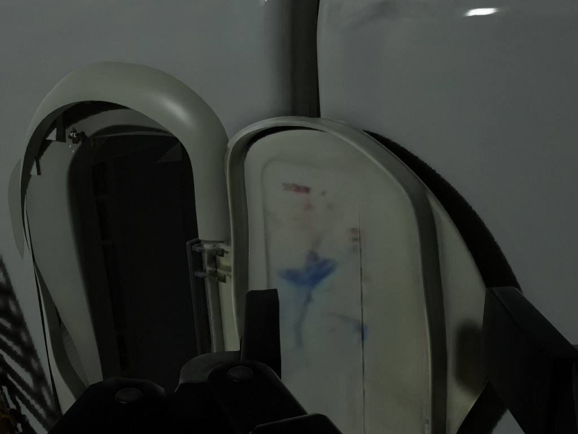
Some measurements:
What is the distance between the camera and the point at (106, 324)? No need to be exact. About 36 centimetres from the camera.
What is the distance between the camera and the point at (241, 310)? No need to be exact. About 28 centimetres from the camera.
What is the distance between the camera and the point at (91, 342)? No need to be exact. About 36 centimetres from the camera.
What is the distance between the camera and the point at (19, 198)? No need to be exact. About 34 centimetres from the camera.
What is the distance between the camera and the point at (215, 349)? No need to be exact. About 30 centimetres from the camera.
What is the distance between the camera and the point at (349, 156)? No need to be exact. About 23 centimetres from the camera.
